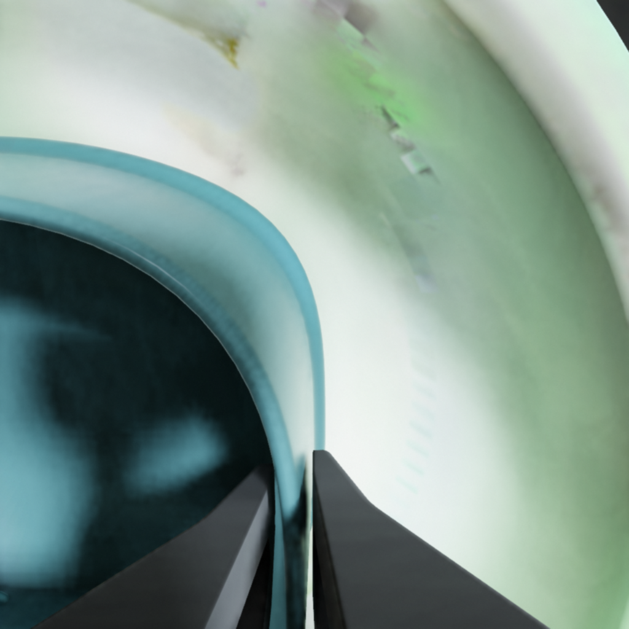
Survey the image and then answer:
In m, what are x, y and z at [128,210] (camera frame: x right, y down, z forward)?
(-0.029, -0.016, 0.099)

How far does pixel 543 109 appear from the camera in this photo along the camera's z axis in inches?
3.69

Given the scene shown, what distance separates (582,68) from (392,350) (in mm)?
104

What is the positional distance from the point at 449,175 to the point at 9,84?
4.57 inches

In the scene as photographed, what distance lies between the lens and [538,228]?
4.58 inches

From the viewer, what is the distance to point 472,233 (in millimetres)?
142

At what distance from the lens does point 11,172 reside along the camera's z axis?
10.9 centimetres

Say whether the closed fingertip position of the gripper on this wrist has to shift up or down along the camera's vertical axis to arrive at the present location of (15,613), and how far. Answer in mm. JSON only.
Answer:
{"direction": "down", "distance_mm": 46}

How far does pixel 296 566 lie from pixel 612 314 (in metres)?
0.067

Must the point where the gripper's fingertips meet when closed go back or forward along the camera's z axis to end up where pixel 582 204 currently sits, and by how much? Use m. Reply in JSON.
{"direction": "back", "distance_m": 0.025}

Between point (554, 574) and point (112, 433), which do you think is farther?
point (112, 433)

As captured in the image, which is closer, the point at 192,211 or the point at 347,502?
the point at 347,502

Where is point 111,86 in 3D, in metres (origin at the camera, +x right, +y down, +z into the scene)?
(-0.053, -0.059, 0.165)

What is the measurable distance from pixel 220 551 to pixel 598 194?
0.075 m

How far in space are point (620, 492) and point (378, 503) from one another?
0.086 m

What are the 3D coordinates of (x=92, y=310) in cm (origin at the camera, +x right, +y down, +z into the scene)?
(-5.4, -0.1, 15.4)

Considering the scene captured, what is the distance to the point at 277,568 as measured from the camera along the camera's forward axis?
0.438 ft

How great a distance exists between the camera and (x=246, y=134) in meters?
0.167

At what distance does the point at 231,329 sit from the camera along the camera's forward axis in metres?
0.089

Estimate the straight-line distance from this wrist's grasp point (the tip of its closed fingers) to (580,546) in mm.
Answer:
63

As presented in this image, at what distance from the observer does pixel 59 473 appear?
167mm

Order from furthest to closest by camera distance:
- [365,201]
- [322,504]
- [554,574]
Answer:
[365,201], [554,574], [322,504]

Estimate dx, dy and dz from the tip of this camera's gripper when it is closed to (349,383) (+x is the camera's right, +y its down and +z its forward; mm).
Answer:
(15, -12, 68)

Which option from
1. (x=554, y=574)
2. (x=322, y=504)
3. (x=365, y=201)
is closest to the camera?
(x=322, y=504)

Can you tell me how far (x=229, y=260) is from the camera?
109 mm

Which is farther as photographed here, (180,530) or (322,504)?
(180,530)

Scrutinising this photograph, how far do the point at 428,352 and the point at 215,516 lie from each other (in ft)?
0.319
